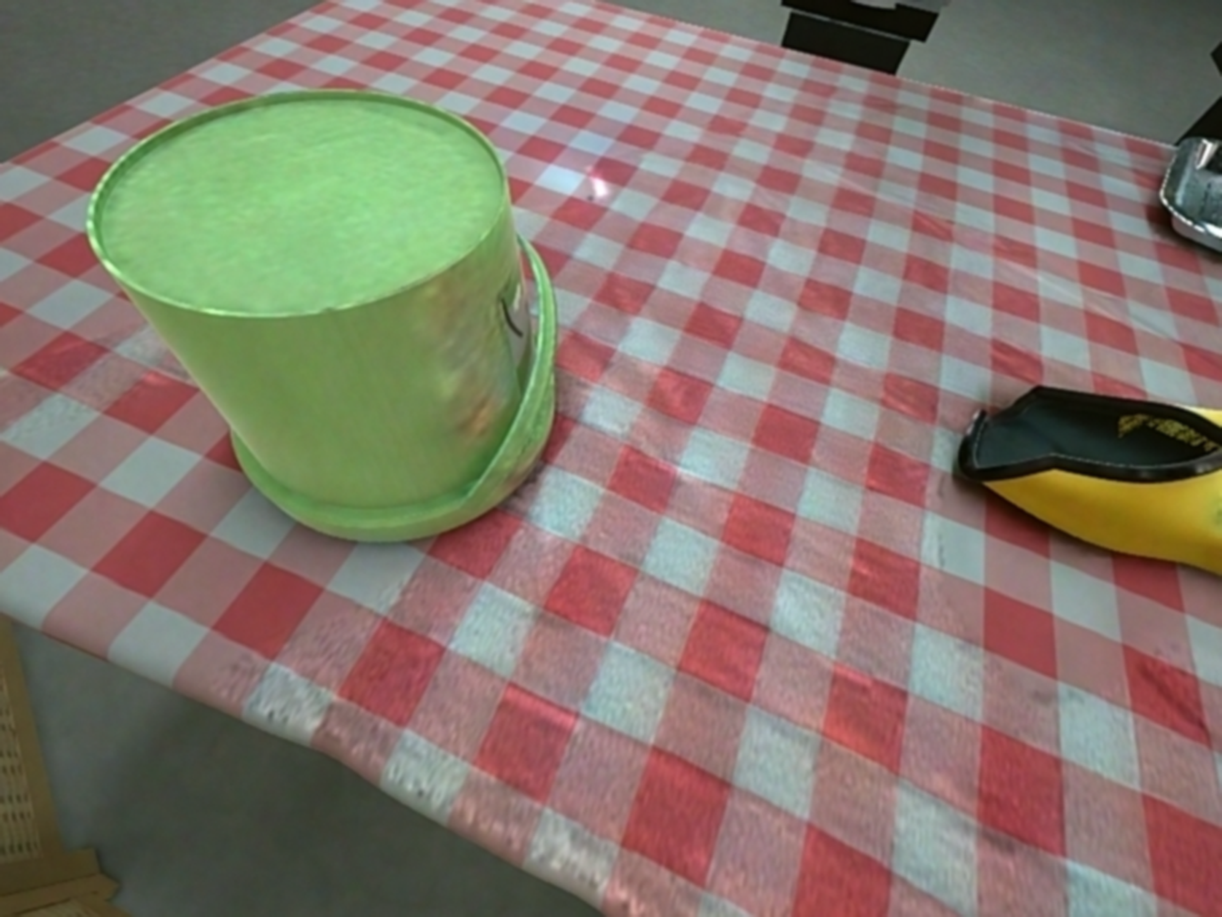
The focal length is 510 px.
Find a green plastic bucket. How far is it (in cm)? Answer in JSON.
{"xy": [325, 242], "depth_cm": 15.2}
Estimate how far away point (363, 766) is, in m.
0.184
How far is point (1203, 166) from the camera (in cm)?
46.3
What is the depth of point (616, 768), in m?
0.188
